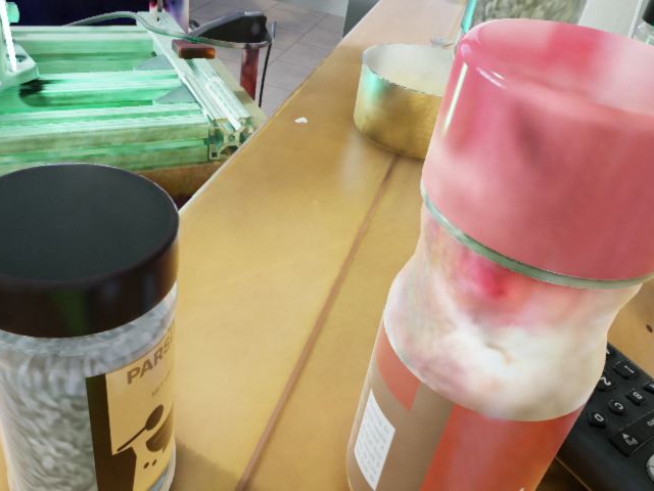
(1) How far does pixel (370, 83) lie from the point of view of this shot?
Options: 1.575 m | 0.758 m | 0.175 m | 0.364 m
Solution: 0.364 m
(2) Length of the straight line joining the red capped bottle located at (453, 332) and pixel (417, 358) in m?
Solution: 0.011 m
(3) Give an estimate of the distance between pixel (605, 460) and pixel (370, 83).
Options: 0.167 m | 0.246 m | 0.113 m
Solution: 0.246 m
